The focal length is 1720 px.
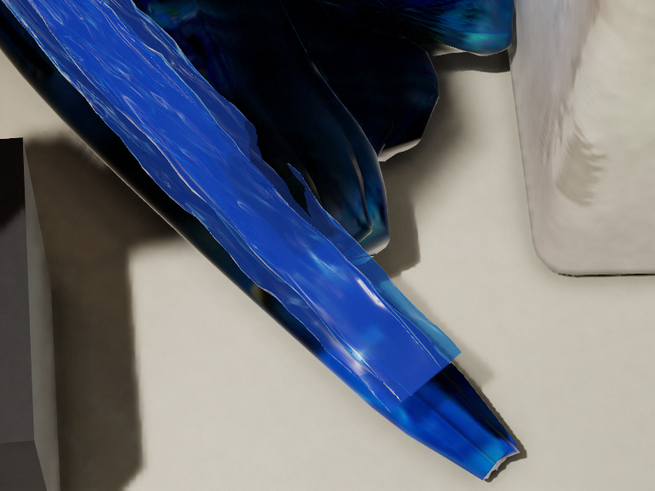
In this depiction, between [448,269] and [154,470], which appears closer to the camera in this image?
[154,470]

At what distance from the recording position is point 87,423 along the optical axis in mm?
800

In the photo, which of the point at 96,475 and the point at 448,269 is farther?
the point at 448,269

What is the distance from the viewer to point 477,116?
89.8 centimetres

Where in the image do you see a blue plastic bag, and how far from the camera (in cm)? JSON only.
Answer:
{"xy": [388, 330], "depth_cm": 72.9}

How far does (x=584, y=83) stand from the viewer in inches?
28.69

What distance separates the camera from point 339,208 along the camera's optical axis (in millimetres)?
768

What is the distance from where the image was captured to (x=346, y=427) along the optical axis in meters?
0.805

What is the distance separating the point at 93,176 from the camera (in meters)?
0.869

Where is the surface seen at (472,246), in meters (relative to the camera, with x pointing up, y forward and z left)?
(-0.001, 0.858, -0.073)

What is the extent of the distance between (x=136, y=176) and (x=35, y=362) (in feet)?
0.514

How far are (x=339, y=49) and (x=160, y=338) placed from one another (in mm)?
173

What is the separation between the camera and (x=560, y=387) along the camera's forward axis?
0.820m

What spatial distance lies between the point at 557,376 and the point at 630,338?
0.140 feet

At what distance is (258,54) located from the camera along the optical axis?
2.707 ft

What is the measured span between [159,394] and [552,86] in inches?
9.18

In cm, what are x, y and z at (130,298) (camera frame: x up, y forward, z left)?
(-2.6, 83.4, 9.5)

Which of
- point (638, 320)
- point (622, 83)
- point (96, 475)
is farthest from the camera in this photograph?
point (638, 320)
